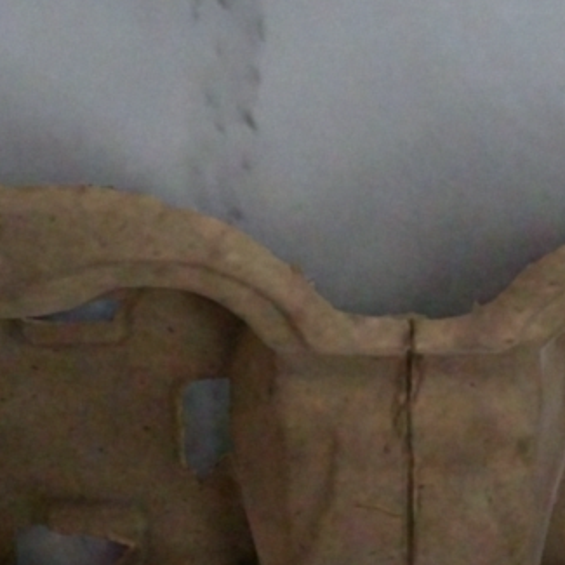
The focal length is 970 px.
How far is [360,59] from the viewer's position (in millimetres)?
148

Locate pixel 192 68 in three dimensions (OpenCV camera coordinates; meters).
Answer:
(-0.013, -0.032, 0.151)

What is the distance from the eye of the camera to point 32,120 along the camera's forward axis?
156 mm

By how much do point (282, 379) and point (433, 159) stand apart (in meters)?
0.04

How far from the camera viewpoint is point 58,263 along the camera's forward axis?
4.52 inches

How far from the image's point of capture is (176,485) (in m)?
0.17

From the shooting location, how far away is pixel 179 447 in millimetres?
168

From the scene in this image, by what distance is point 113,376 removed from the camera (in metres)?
0.17

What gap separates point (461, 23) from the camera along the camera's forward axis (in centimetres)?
14.5

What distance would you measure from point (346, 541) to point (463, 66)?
73 millimetres

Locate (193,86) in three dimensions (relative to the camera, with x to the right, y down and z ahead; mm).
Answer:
(-13, -30, 152)

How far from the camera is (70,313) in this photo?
16.7cm

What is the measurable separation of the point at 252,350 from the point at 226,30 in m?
0.05

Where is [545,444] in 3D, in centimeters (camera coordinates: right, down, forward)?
(3.8, 2.3, 13.6)

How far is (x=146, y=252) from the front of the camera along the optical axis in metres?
0.11

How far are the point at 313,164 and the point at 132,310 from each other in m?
0.04
